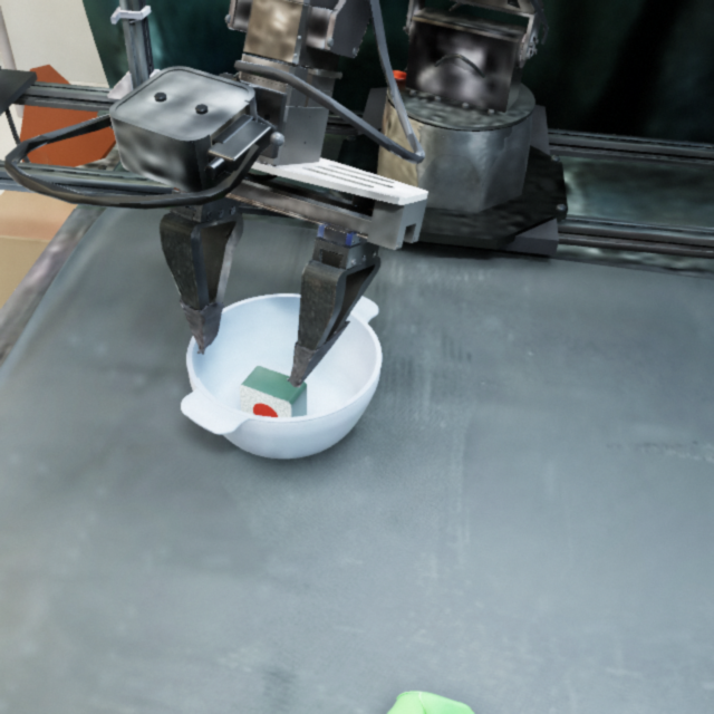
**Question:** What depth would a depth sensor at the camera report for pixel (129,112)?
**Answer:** About 33.3 cm

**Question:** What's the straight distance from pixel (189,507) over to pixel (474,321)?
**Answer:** About 26.5 cm

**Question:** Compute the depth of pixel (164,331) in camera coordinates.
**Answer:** About 61.3 cm

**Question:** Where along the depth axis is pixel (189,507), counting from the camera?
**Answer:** About 49.3 cm

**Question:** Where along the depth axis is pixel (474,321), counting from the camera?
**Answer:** About 63.7 cm

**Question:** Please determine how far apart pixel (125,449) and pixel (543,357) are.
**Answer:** About 30.0 cm

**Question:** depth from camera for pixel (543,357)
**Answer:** About 60.9 cm

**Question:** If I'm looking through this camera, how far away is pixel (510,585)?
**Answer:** About 46.1 cm

